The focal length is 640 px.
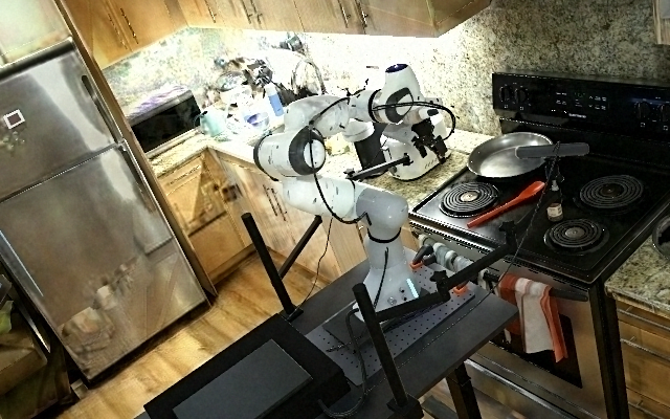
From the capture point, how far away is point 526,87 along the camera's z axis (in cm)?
235.4

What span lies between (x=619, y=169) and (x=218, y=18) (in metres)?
2.229

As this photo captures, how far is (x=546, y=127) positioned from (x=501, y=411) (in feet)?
3.829

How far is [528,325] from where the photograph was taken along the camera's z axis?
6.588ft

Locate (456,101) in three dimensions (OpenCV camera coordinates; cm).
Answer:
(53.6, -47.6, 281.2)

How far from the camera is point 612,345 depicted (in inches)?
77.35

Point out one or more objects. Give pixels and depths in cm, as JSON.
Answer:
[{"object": "flat black box", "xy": [257, 380], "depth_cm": 177.2}, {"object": "red utensil", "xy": [523, 196], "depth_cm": 219.4}, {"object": "burner", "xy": [574, 237], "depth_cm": 193.2}]

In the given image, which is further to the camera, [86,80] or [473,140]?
[86,80]

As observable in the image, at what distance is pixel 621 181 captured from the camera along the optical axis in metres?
2.085

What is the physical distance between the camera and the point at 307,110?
1.600 meters

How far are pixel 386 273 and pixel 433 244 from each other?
1.377 feet

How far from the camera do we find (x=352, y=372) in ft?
5.970

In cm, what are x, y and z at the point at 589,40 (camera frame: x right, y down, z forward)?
(85.0, -56.3, 213.4)

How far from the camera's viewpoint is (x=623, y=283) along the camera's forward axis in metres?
1.808

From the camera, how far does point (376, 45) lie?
9.965ft

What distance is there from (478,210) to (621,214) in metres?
0.481

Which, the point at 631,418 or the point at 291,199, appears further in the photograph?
the point at 631,418

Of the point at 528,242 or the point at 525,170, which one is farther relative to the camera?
the point at 525,170
